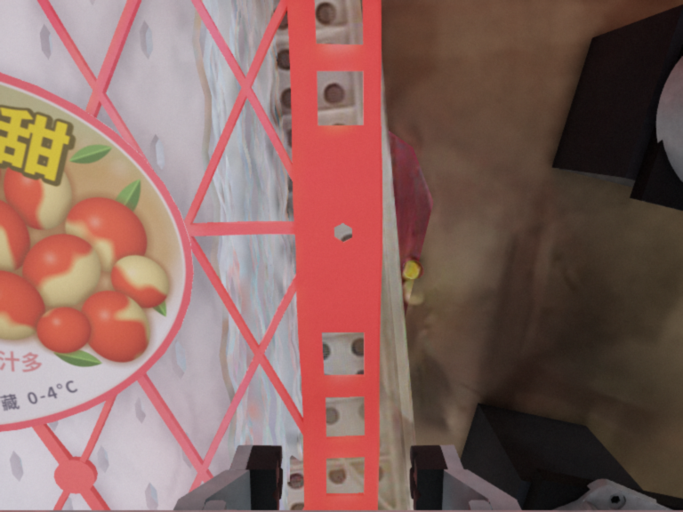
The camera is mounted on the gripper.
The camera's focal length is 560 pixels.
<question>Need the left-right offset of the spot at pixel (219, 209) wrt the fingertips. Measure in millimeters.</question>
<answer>41 to the left</answer>
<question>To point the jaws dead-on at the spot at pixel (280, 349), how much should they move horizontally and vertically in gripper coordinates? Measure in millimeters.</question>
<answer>37 to the left / 11 down</answer>
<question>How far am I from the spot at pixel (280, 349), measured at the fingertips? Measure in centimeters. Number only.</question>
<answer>14.1</answer>
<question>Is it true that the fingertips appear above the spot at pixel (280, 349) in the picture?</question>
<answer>no</answer>
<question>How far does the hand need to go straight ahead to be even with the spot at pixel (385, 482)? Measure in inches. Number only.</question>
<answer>7.4</answer>
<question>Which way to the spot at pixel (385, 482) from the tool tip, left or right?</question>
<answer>right</answer>
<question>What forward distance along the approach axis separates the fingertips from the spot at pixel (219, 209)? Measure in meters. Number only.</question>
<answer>0.005</answer>
